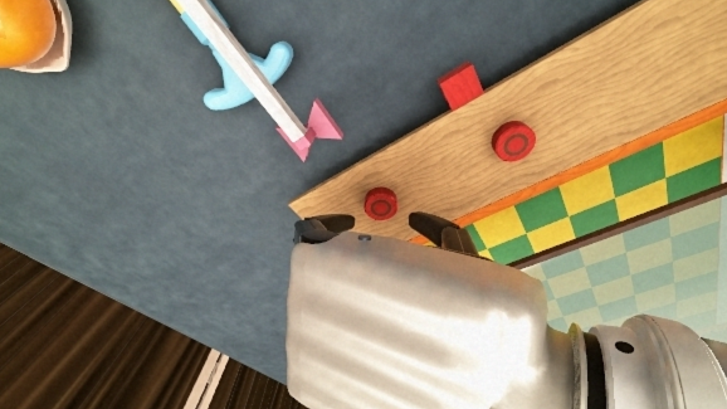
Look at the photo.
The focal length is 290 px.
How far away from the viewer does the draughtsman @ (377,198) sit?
The camera is 21.9cm from the draughtsman @ (377,198).

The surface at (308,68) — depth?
Its depth is about 21.7cm.

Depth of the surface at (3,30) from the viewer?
The surface at (3,30) sits about 16.7cm away.

